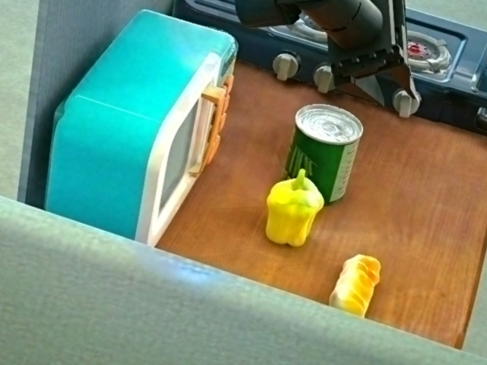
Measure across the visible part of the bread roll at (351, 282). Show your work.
True size ≈ 3.5 cm
Endpoints: (339, 277), (373, 291)
Size in pixels = √((373 − 339)² + (291 − 277)²) = 37 px
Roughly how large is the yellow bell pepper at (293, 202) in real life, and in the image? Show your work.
True size ≈ 6.9 cm
Endpoints: (274, 241), (307, 178)
Size in pixels = √((307 − 274)² + (241 − 178)²) = 71 px
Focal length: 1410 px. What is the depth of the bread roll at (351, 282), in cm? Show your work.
Distance = focal length × true size ÷ size in pixels = 1410 × 3.5 ÷ 37 = 133.4 cm
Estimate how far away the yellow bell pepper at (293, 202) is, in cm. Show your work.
Distance = focal length × true size ÷ size in pixels = 1410 × 6.9 ÷ 71 = 137.0 cm
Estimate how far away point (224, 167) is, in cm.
146.5
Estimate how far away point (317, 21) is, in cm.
145.9
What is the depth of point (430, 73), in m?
1.61
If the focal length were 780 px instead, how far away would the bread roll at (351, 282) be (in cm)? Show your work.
Distance = focal length × true size ÷ size in pixels = 780 × 3.5 ÷ 37 = 73.8 cm
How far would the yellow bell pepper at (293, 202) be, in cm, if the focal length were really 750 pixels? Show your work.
Distance = focal length × true size ÷ size in pixels = 750 × 6.9 ÷ 71 = 72.9 cm
